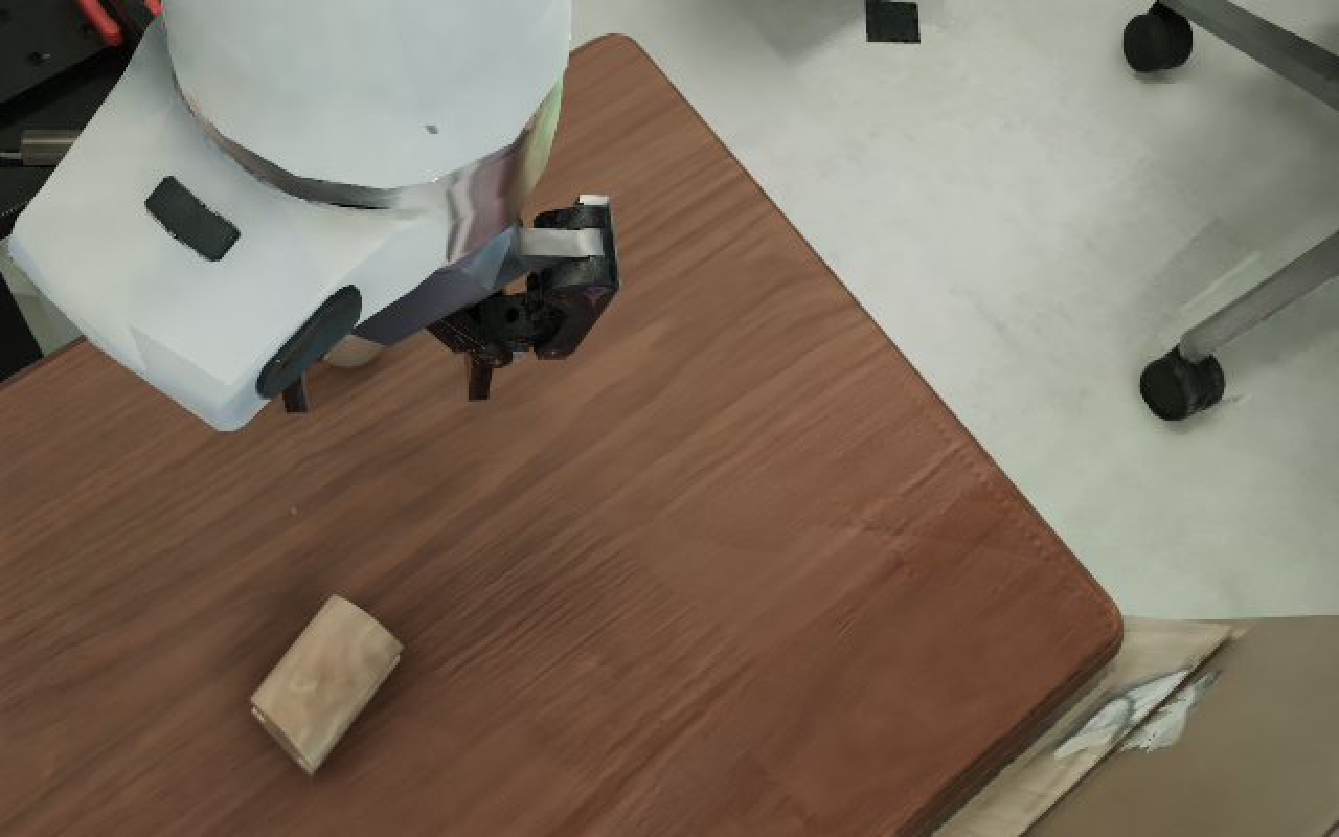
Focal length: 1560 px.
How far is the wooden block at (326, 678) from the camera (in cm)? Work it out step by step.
True span ≈ 5.6 cm
Opposite edges: (276, 742), (374, 619)
Span in pixels = √((374 - 276)² + (742 - 619)²) = 157 px
Depth = focal length · true span / span in pixels = 1560 · 5.6 / 157 = 55.6 cm
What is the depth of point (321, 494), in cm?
59.3
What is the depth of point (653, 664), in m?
0.59
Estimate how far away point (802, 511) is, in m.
0.62
